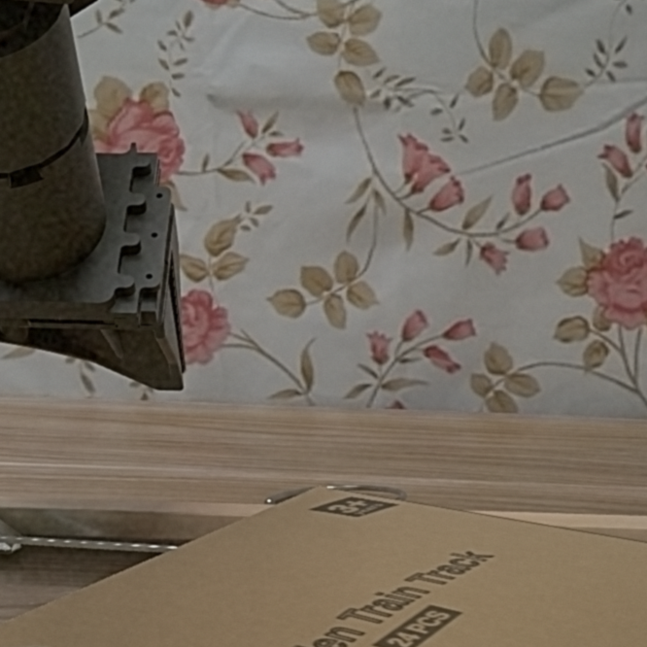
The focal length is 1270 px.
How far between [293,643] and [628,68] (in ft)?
2.057

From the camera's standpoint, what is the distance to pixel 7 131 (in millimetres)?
395

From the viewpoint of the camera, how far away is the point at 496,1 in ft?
2.686

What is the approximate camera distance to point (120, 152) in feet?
2.675

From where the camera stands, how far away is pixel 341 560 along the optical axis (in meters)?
0.347

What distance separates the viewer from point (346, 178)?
2.715ft

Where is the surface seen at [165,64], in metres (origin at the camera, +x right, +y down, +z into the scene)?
(-0.101, -0.165, 0.808)

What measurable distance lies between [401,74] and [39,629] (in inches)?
23.16

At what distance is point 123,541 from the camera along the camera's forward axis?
21.84 inches

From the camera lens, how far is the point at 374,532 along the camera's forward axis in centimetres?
37.5

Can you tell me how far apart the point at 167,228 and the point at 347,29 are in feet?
1.224

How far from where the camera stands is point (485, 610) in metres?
0.311

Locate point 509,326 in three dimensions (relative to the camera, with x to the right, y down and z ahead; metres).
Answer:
(0.123, 0.002, 0.851)

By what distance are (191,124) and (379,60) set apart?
0.127m
